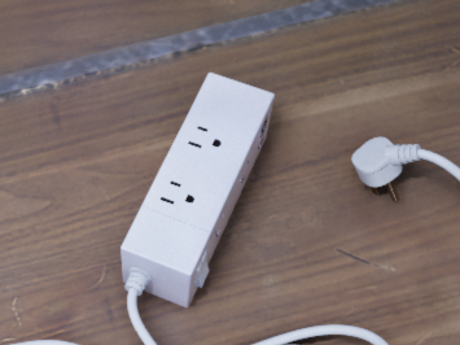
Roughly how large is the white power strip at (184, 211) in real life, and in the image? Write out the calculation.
Real size ≈ 14.8 cm
Edges: (150, 293), (240, 81)
Size in the image = √((240 - 150)² + (293 - 81)²) = 230 px
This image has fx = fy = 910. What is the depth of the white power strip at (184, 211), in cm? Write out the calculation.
Distance from the camera = focal length × real size / size in the image = 910 × 14.8 / 230 = 58.6 cm
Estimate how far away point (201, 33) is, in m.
0.668
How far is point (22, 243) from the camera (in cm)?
60.0
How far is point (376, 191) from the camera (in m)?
0.595
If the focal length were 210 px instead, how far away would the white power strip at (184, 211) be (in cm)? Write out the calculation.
Distance from the camera = focal length × real size / size in the image = 210 × 14.8 / 230 = 13.5 cm
